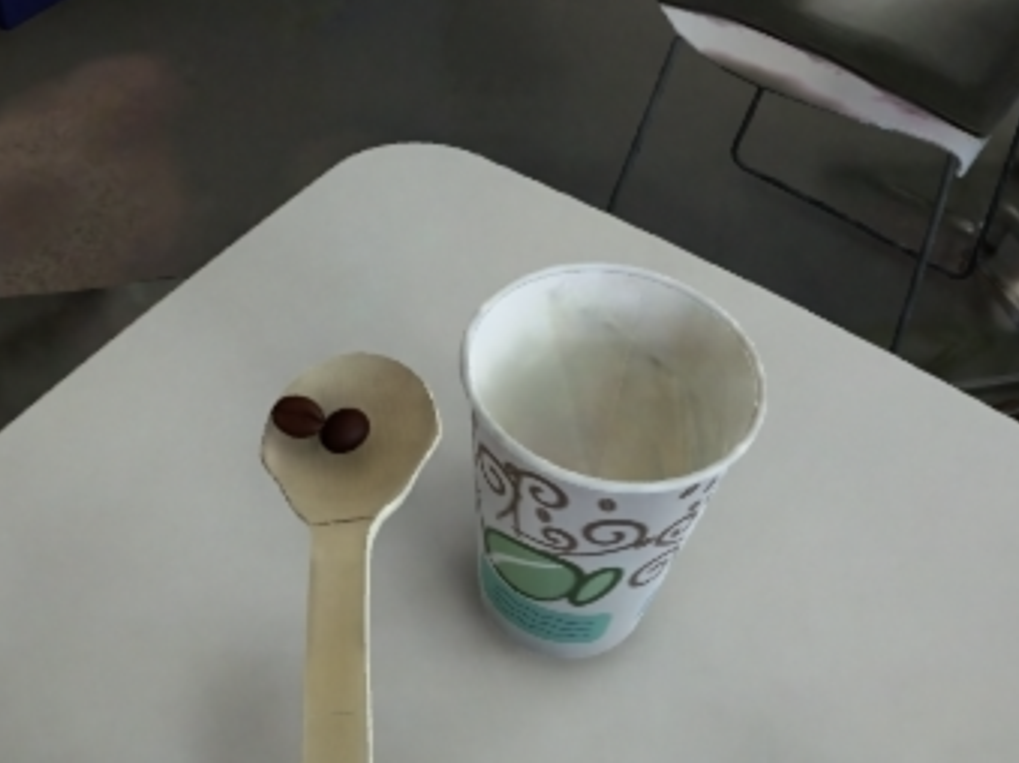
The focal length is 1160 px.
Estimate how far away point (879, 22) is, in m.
1.252
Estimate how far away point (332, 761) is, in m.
0.173
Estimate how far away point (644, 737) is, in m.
0.371
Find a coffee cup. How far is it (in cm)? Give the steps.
Location: (650, 419)
Edge pixels: (602, 261), (635, 624)
Size in pixels = √((635 - 602)² + (624 - 261)²) = 364 px
Actual size ≈ 12.0 cm
Depth = focal length × actual size / size in pixels = 1160 × 12.0 / 364 = 38.2 cm
